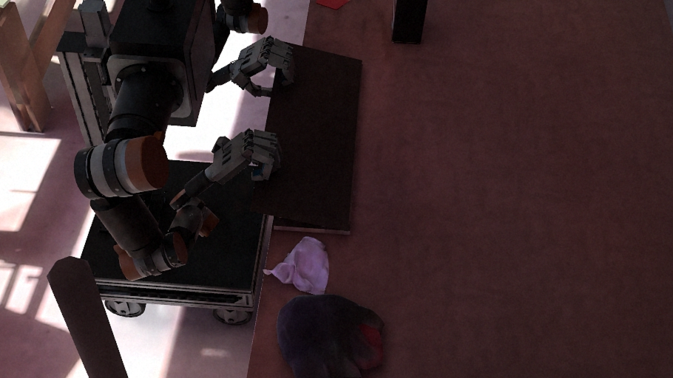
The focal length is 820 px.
Let me know how far beyond the crumpled rag at (312,268) the flat red shard at (329,1) sits along the viewing direction. [meters]
~0.72 metres.
Let me know how far beyond the point at (260,349) the point at (140,283) sits along the viewing direction. [meters]
~0.64 metres.
Let me know how far beyond the dark brown board at (282,224) the point at (623,36) sits along the viewing direction. [meters]
~0.56 metres.
Let me know how far beyond the point at (342,143) the point at (535,18) sits along the viewing direction. [meters]
~0.43 metres.
In this picture, how far from the camera is the point at (418,219)? [meters]
~2.23 metres.
Guess how far the point at (398,254) is from the lens. [meters]
~2.15 metres.
what is distance between the dark brown board at (282,224) and the crumpled rag at (312,268)
[meters]
~0.16 metres.
Q: distance between the flat red shard at (329,1) and the point at (398,254)? [meters]
~1.08 metres.
